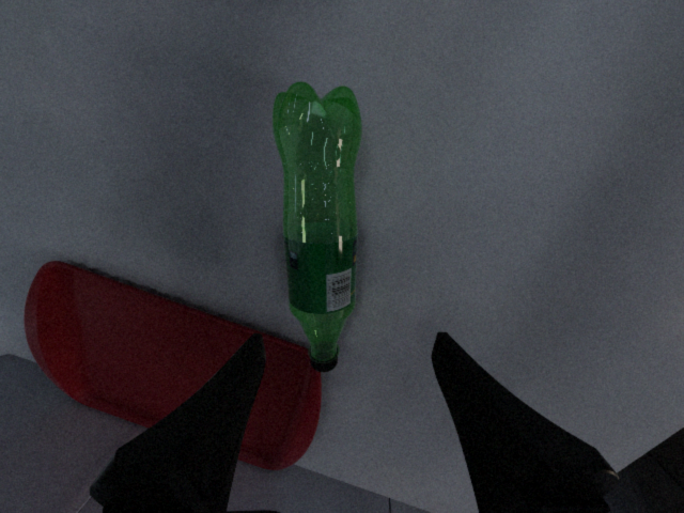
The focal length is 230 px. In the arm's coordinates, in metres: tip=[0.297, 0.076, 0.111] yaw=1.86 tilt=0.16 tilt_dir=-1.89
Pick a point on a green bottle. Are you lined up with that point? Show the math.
Green bottle: pixel (320, 161)
Spot straight below the gripper: (359, 271)
Offset right in the image ≈ -0.025 m
Offset up in the image ≈ 0.102 m
Image right, in the arm's axes = (cos(yaw), sin(yaw)) = (cos(1.86), sin(1.86)) = (-0.285, 0.958)
Image up, in the arm's axes = (-sin(yaw), cos(yaw)) = (-0.958, -0.285)
Move = offset right × image right + offset up × image up = -0.025 × (-0.285, 0.958) + 0.102 × (-0.958, -0.285) = (-0.091, -0.053) m
Goal = tip + move = (0.297, 0.076) + (-0.091, -0.053) = (0.206, 0.023) m
Distance to move = √((-0.091)² + (-0.053)²) = 0.105 m
Lined up (within 0.02 m)? 0.105 ≥ 0.02, so no
